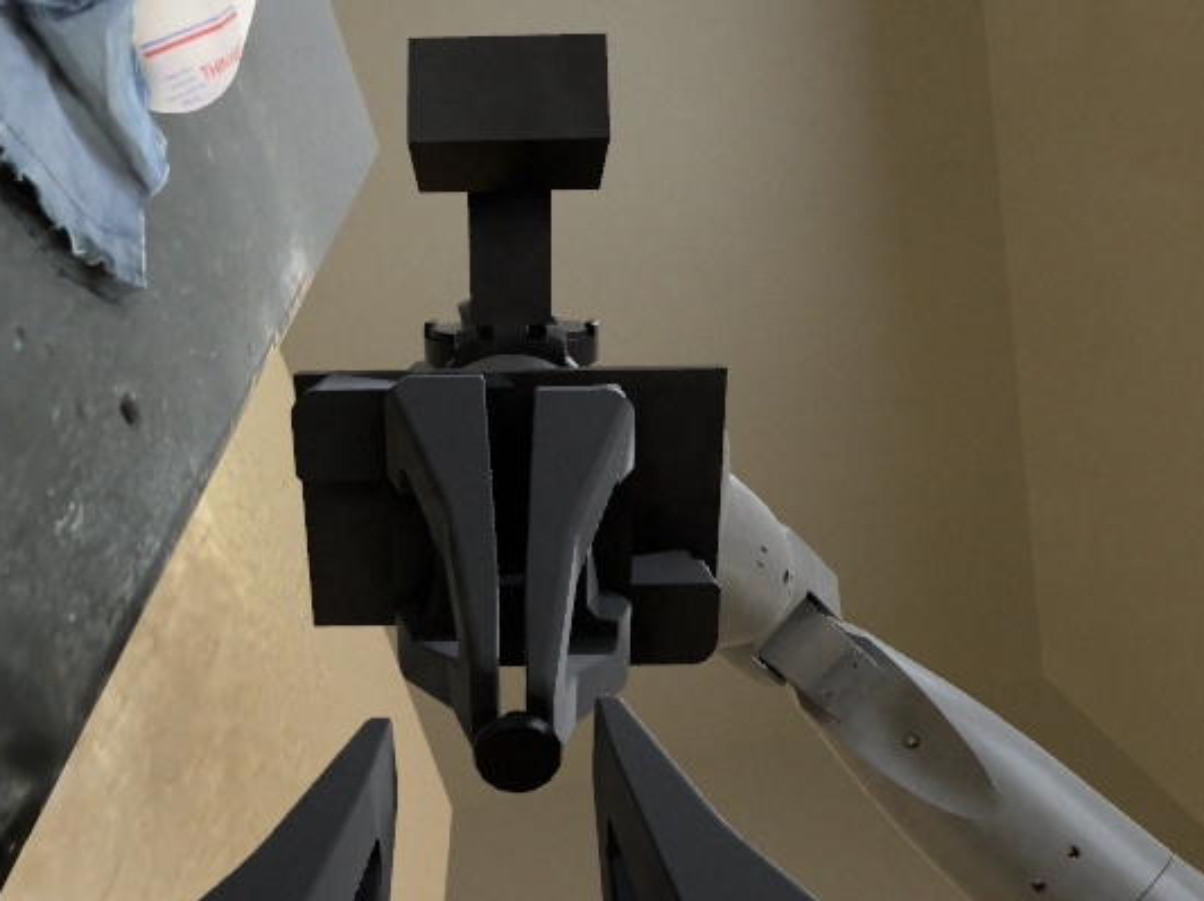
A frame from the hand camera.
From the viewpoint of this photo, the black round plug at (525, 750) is 0.104 m away.
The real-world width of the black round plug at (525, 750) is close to 0.011 m.
